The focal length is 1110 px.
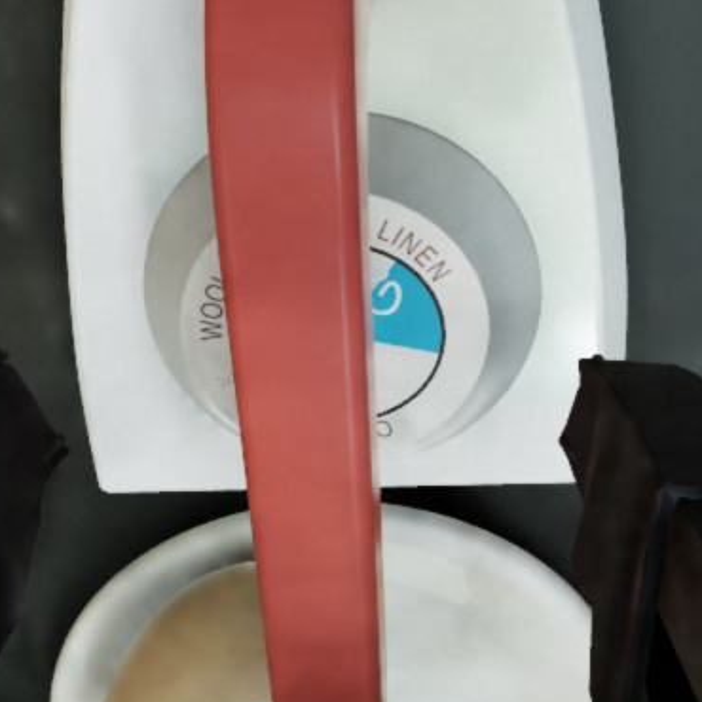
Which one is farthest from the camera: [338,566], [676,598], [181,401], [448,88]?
[181,401]

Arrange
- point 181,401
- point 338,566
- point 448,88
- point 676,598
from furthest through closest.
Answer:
point 181,401 > point 448,88 > point 338,566 > point 676,598

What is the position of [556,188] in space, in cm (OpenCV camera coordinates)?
(2.3, -1.8, 12.6)

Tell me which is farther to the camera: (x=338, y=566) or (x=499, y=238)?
(x=499, y=238)

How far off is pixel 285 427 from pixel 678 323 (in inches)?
3.79

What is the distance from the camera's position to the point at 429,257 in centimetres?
12.1

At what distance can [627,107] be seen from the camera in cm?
14.7

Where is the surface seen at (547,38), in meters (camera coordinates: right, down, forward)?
(0.021, -0.033, 0.117)

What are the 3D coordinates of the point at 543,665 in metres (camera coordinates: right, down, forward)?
(0.033, 0.053, 0.189)

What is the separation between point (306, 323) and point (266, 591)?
26 millimetres

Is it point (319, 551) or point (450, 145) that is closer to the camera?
point (319, 551)

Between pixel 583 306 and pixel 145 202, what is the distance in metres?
0.05

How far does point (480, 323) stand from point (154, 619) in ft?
0.24

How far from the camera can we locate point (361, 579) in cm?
9.1

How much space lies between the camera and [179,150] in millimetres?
126

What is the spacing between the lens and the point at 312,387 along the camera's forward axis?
8.2 centimetres

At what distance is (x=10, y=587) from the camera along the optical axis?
0.09 m

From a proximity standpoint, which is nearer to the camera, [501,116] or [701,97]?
[501,116]

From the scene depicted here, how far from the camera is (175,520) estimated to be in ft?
0.61

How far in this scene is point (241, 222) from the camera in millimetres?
75

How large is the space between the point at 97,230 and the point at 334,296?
61 millimetres

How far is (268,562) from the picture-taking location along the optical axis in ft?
0.30

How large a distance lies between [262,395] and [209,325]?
4.5 cm
